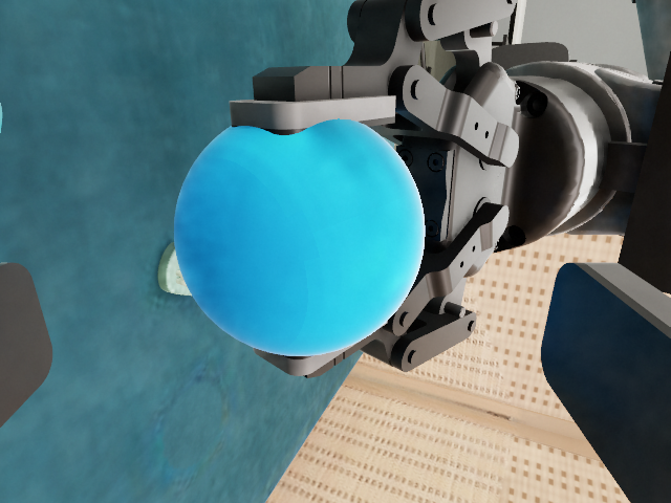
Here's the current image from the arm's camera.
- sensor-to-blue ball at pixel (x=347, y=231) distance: 8 centimetres
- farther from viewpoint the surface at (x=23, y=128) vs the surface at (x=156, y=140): the surface at (x=156, y=140)
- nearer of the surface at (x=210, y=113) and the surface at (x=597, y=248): the surface at (x=210, y=113)
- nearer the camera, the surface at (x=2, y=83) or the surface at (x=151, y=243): the surface at (x=2, y=83)
